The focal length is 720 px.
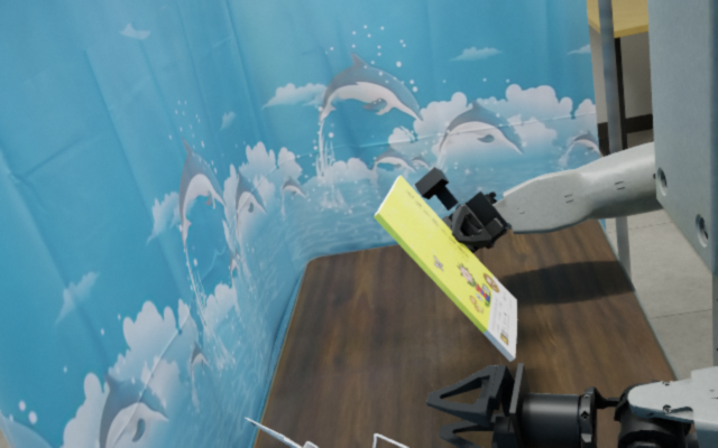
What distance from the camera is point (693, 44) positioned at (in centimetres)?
62.5

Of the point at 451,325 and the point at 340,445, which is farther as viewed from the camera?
the point at 451,325

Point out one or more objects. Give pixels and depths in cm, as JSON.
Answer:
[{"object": "picture book", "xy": [415, 230], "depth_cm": 89.4}, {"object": "white folding book stand", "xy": [309, 444], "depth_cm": 92.5}]

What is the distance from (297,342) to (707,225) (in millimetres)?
762

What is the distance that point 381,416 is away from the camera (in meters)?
1.042

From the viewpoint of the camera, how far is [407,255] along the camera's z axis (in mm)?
1458

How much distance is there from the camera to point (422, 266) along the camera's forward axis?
2.790ft

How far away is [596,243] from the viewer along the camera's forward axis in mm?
1338

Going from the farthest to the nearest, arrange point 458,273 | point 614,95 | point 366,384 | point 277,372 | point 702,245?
point 614,95
point 277,372
point 366,384
point 458,273
point 702,245

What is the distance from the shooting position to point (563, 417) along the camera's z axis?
2.318 feet

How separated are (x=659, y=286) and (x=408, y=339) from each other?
1.552 metres

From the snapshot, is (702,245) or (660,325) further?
(660,325)

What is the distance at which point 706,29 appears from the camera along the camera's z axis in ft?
1.936

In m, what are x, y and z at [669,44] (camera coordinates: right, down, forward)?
(0.298, -0.173, 0.691)

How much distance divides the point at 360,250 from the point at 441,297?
0.939 ft

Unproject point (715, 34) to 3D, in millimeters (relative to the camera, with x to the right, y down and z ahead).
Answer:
(288, -154, 581)

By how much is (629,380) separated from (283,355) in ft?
1.837

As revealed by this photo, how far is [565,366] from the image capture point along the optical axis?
3.442ft
